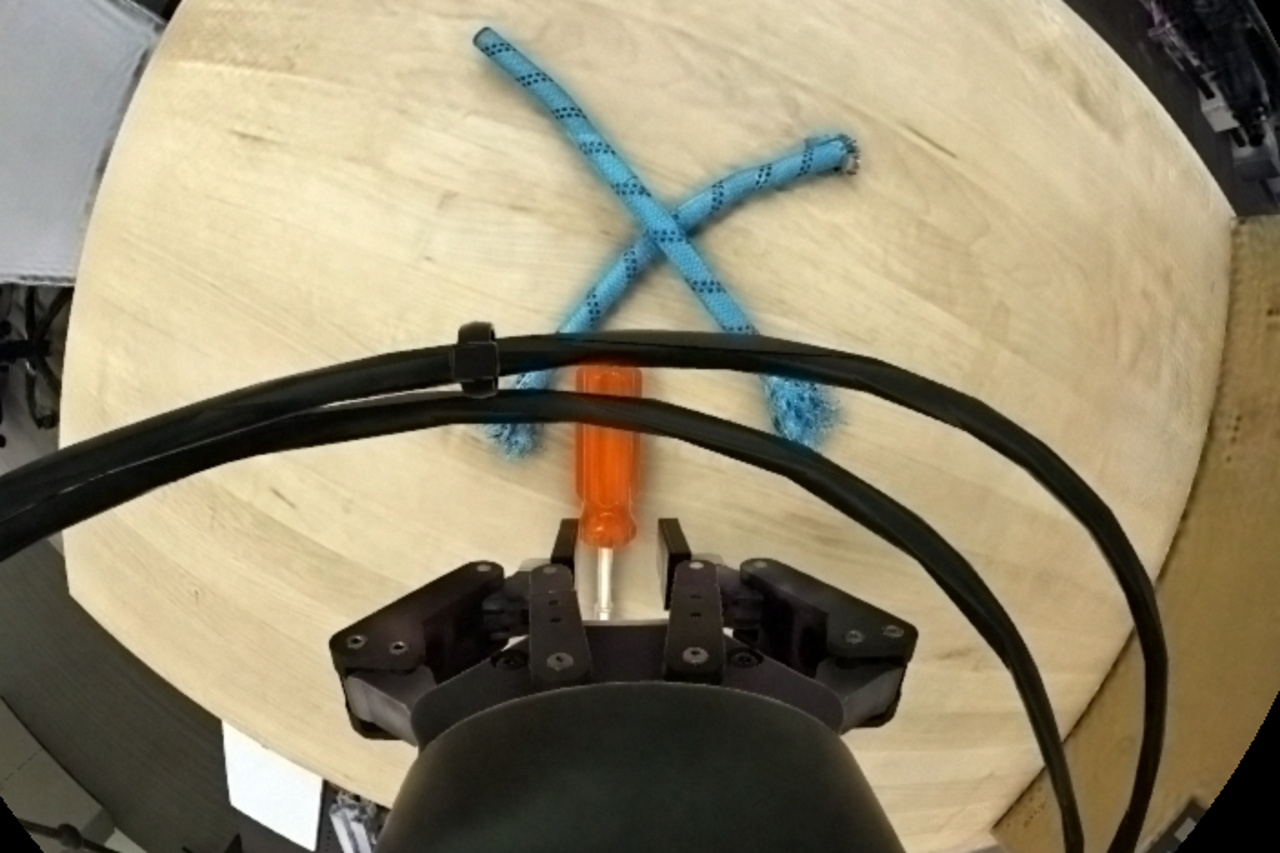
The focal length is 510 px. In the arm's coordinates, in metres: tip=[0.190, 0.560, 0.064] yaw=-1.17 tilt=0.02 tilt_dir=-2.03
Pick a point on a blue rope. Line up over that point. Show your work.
Blue rope: at (760, 175)
Going straight down, the gripper lands at: (616, 508)
Gap right in the picture ≈ 0.071 m
Gap up in the picture ≈ 0.155 m
Picture right, in the arm's axes = (cos(yaw), sin(yaw)) = (cos(-1.17), sin(-1.17)) = (0.390, -0.921)
Picture up, in the arm's axes = (-sin(yaw), cos(yaw)) = (0.921, 0.390)
Move = gap right * picture right + gap up * picture up = 0.071 * (0.390, -0.921) + 0.155 * (0.921, 0.390) = (0.170, -0.005) m
Goal = tip + move = (0.190, 0.560) + (0.170, -0.005) = (0.360, 0.555) m
Distance to move = sqrt(0.170^2 + (-0.005)^2) = 0.170 m
Already lined up (within 0.02 m)? 0.170 >= 0.02, so no
